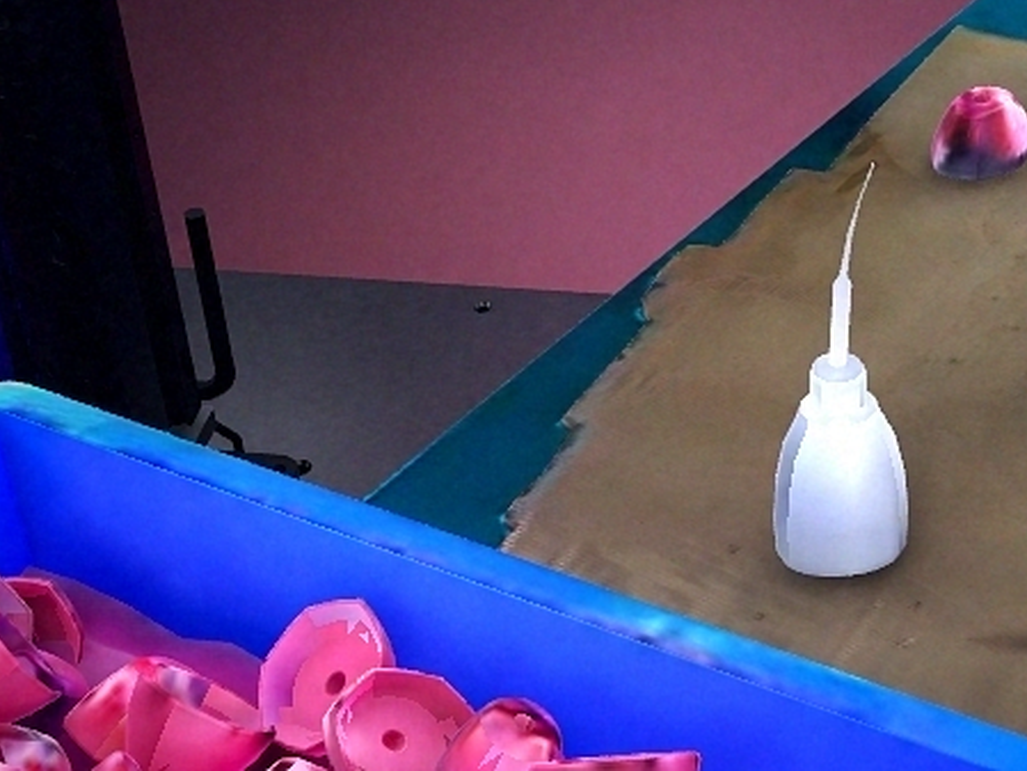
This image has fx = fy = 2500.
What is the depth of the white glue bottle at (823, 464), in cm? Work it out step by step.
Actual size ≈ 3.3 cm
Edges: (778, 464), (902, 464)
Apparent size = 902 − 778 = 124 px
Distance = focal length × actual size / apparent size = 2500 × 3.3 / 124 = 66.5 cm
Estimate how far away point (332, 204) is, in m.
2.186
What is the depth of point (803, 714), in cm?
54.4
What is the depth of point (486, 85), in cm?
234.1
